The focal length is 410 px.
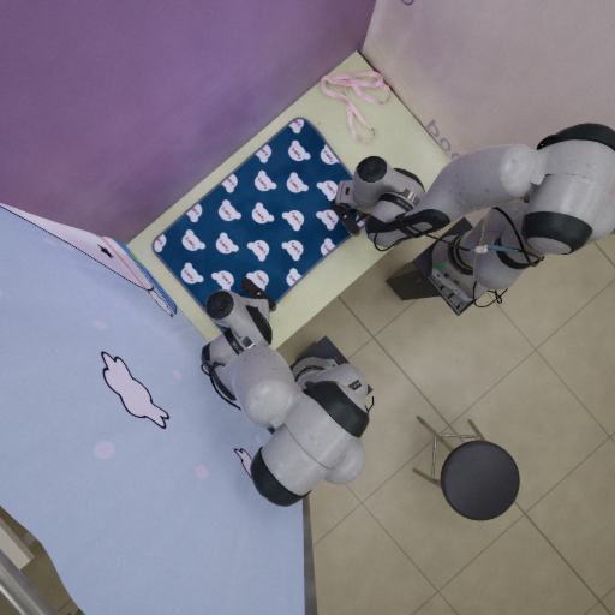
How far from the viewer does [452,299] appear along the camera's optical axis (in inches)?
53.92

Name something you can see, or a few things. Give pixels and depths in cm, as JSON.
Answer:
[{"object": "pink ribbon", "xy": [332, 79], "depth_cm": 135.8}]

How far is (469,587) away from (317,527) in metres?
0.84

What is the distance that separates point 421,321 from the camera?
2.12 metres

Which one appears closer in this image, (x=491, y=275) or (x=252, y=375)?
(x=252, y=375)

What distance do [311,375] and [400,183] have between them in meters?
0.53

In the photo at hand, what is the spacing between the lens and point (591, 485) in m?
2.14

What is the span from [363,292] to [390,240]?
1.14 m

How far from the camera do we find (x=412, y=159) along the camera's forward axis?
4.523 ft

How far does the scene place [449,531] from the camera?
2.12m

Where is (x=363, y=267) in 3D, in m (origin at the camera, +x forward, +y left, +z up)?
(1.370, -0.185, 0.133)

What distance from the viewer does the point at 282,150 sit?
4.465 feet

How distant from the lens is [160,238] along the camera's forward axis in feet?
4.42

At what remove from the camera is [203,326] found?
4.437ft

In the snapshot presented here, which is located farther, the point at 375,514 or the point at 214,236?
the point at 375,514

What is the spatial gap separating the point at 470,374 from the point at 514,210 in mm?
1339

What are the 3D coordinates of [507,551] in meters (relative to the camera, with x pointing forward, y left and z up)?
(2.125, -1.028, -1.257)
